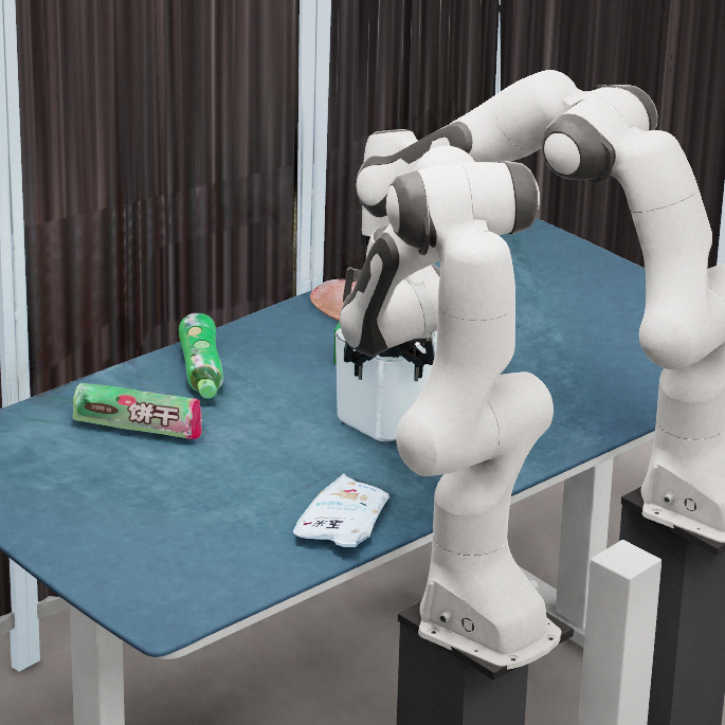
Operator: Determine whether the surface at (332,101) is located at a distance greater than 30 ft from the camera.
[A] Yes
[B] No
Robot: B
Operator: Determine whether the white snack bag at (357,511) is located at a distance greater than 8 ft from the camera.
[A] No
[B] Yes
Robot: B
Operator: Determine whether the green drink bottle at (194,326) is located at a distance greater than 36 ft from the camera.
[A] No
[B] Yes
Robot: A
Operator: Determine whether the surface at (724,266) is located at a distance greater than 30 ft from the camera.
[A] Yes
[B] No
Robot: B
